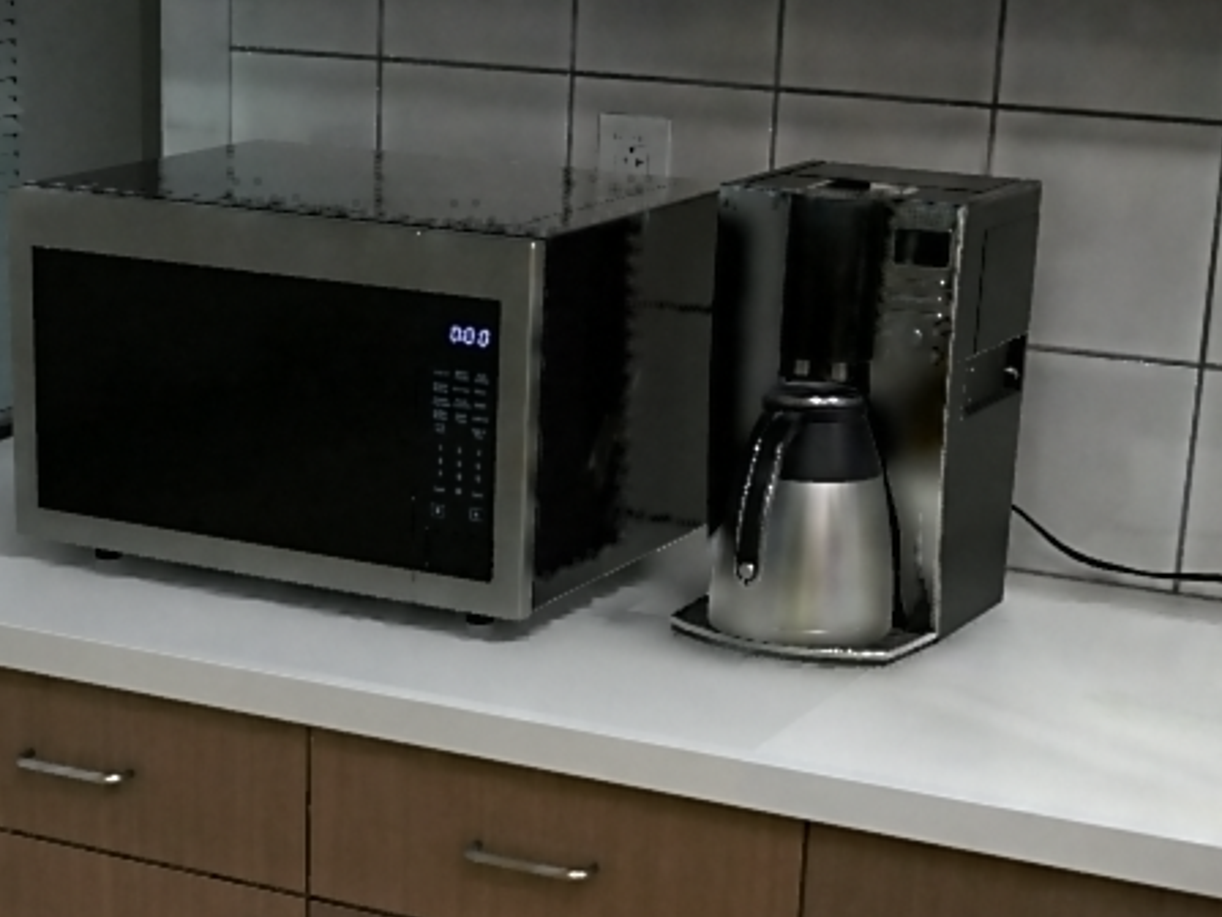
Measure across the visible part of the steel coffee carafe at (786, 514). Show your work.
Real span ~ 13.3 cm
Edges: (722, 514), (889, 514)
Apparent span = 889 - 722 = 167 px
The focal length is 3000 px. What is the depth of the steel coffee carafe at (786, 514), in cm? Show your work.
Distance from the camera = focal length * real span / apparent span = 3000 * 13.3 / 167 = 238.9 cm
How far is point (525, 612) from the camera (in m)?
2.442
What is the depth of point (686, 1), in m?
2.694
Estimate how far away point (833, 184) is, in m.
2.414
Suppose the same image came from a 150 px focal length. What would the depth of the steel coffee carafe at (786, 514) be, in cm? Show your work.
Distance from the camera = focal length * real span / apparent span = 150 * 13.3 / 167 = 11.9 cm
